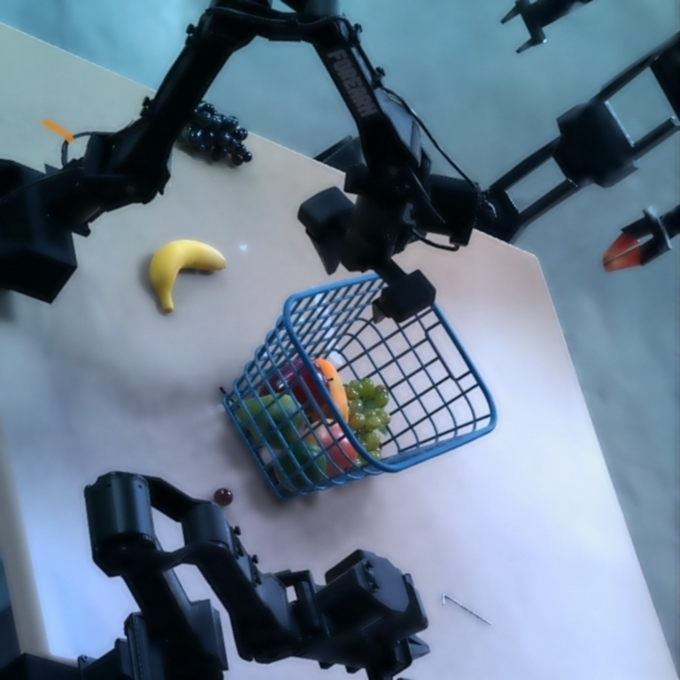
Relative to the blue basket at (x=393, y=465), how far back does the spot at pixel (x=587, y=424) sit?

The spot at pixel (x=587, y=424) sits deeper in the scene than the blue basket at (x=393, y=465), by 2.6 ft.

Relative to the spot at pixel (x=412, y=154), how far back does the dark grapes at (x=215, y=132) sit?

The dark grapes at (x=215, y=132) sit deeper in the scene than the spot at pixel (x=412, y=154), by 1.9 ft.

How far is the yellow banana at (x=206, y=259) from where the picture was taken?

The distance between the camera and the yellow banana at (x=206, y=259) comes out to 9.4 ft.

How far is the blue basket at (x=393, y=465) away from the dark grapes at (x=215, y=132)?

The 3D distance between the blue basket at (x=393, y=465) and the dark grapes at (x=215, y=132) comes to 2.0 ft.

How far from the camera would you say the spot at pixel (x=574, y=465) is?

The distance from the camera to the spot at pixel (x=574, y=465) is 11.0 ft.

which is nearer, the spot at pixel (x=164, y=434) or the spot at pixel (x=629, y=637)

When the spot at pixel (x=164, y=434) and the spot at pixel (x=629, y=637) are compared by distance to the camera, the closer is the spot at pixel (x=164, y=434).

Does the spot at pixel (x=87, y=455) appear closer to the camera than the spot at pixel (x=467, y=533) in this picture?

Yes

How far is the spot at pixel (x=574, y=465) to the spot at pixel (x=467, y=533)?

The vector from the spot at pixel (x=574, y=465) to the spot at pixel (x=467, y=533) has a length of 1.2 ft.

